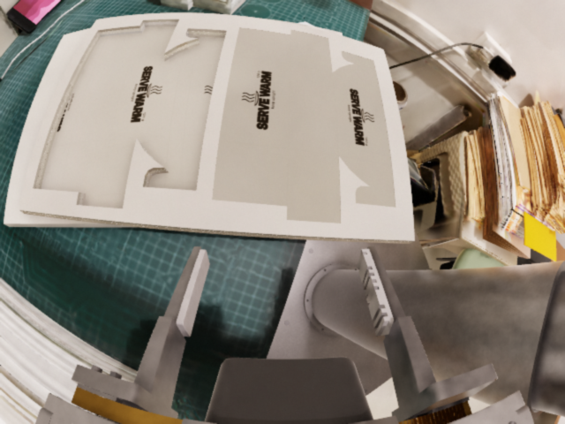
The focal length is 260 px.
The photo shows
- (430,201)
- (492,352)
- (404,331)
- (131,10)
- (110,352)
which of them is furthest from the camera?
(430,201)

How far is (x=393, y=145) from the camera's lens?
10.20 inches

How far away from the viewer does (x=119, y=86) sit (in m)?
0.216

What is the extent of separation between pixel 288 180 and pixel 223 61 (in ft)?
0.486

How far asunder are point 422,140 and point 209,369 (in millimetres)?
1140

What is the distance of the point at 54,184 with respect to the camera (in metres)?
0.182

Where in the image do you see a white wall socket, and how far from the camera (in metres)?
(492, 55), 0.471 metres

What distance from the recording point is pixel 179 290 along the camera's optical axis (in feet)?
0.326

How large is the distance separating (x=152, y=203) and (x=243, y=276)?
0.102 m

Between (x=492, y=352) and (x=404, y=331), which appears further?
(x=492, y=352)

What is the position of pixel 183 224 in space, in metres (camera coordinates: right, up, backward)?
(-0.080, -0.010, -0.196)

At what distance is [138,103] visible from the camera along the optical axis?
21.7 cm

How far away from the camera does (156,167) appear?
0.199m

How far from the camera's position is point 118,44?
224 millimetres

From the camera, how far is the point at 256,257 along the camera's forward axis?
0.231 meters

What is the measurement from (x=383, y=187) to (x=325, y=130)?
82 mm

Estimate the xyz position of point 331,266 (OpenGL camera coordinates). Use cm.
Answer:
(12.7, -14.0, -64.5)

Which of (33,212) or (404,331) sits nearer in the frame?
(404,331)
